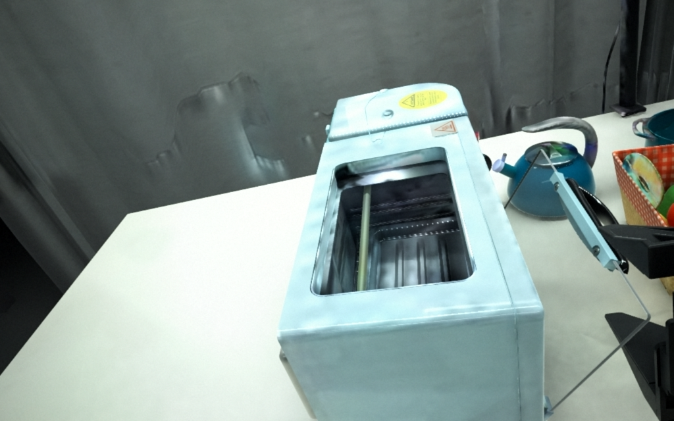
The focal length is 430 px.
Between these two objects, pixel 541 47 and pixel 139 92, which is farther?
pixel 139 92

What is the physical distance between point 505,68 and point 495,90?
6.9 cm

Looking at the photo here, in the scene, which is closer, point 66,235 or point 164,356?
point 164,356

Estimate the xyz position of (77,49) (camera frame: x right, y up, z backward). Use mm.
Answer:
(-771, 479, -1290)

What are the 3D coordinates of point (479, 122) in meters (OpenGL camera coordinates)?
(0.449, 0.277, -1.365)

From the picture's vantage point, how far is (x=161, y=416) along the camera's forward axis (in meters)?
0.528

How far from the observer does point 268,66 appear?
1.297 meters

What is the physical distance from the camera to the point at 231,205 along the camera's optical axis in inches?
36.48

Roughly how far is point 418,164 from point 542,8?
935 millimetres

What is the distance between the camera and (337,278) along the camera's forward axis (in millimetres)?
464

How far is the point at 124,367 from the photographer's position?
2.010ft

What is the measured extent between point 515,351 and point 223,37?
123.5 centimetres

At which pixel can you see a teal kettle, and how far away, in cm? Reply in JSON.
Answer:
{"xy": [574, 168], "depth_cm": 61.2}

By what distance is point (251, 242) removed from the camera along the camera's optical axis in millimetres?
790

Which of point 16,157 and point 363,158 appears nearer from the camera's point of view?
point 363,158

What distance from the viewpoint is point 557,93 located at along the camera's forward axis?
127.5 cm

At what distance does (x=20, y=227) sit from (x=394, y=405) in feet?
6.097

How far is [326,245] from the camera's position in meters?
0.405

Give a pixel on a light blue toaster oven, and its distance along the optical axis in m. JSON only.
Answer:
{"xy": [350, 351], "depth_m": 0.311}
